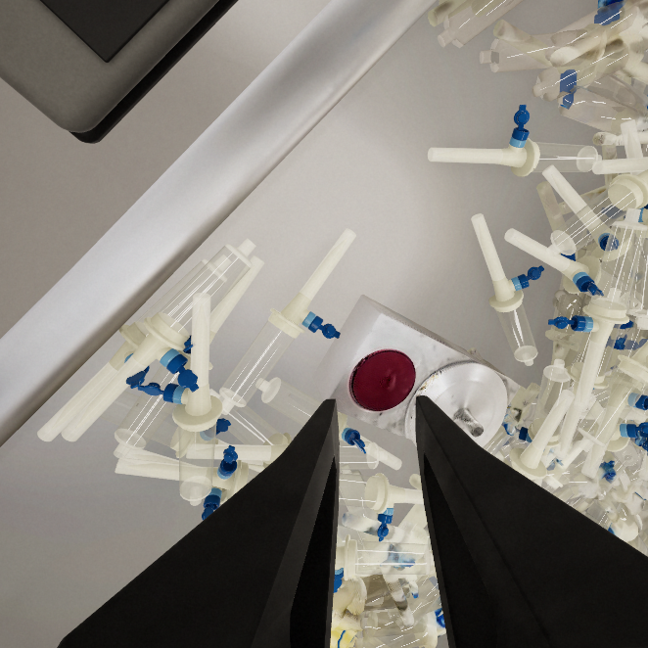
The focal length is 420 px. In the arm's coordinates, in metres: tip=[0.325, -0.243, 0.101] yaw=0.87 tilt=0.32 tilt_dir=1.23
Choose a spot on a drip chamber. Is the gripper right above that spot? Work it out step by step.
Drip chamber: pixel (511, 304)
Spot straight below the gripper: (315, 315)
Error right in the picture ≈ 0.102 m
Error up in the picture ≈ -0.011 m, ignoring height (the point only appears above the landing spot because of the viewpoint)
Picture right, in the arm's axes = (cos(yaw), sin(yaw)) = (cos(0.87), sin(0.87)) = (0.645, 0.764)
Picture up, in the arm's axes = (-sin(yaw), cos(yaw)) = (-0.764, 0.645)
Move = error right × picture right + error up × picture up = 0.102 × (0.645, 0.764) + (-0.011) × (-0.764, 0.645) = (0.074, 0.071) m
New position = tip + move = (0.325, -0.243) + (0.074, 0.071) = (0.399, -0.172) m
Distance to move = √(0.074² + 0.071²) = 0.103 m
Lined up (within 0.02 m)? 0.103 ≥ 0.02, so no
